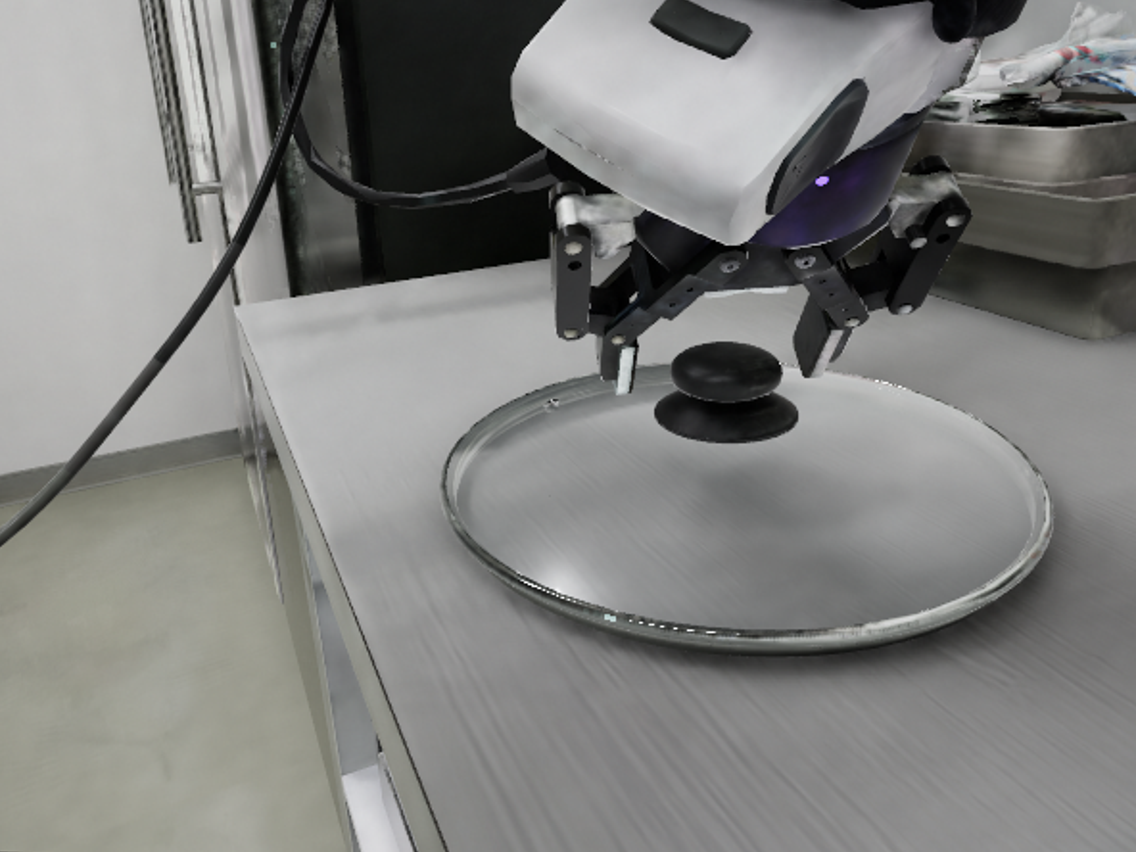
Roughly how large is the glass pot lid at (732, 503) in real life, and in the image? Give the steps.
True size ≈ 22.8 cm
Opposite edges: (466, 430), (1018, 583)
Size in the image = sqrt((1018 - 466)^2 + (583 - 430)^2) = 573 px
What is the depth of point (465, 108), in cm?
82.1
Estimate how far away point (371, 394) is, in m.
0.514
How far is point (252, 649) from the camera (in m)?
1.765
